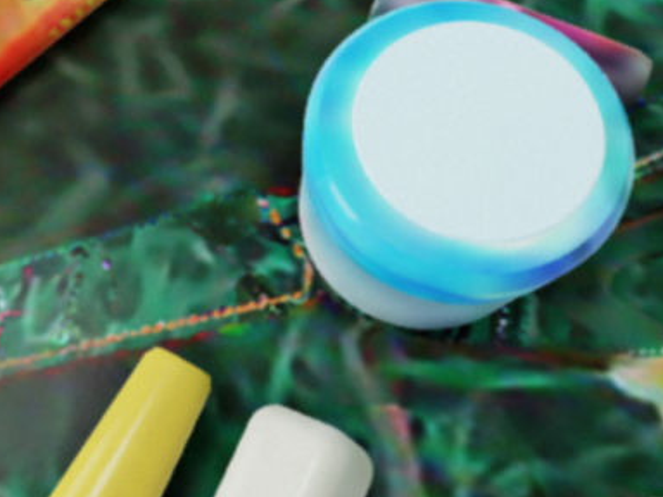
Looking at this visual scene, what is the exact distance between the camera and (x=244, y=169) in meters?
0.151

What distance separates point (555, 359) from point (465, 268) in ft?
0.168

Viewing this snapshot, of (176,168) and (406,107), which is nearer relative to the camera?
(406,107)

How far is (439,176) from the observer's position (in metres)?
0.109

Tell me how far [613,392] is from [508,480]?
0.029 meters

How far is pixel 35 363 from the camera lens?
0.432 feet

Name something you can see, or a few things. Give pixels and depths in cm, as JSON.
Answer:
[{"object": "yellow tube", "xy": [104, 473], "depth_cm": 11.0}]

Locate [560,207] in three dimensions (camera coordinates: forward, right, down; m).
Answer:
(0.109, 0.035, -0.006)

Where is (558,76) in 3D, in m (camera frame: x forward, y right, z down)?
(0.117, 0.037, -0.029)

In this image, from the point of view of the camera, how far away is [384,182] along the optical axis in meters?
0.107

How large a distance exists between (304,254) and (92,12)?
8.2 centimetres

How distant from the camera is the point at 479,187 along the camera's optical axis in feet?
0.357

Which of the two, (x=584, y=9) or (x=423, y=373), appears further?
(x=584, y=9)

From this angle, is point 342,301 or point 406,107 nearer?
point 406,107

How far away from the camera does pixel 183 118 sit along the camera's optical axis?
0.153m

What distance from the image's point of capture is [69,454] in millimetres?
127

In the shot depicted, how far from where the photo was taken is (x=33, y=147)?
147 mm

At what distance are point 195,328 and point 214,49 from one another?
2.74 inches
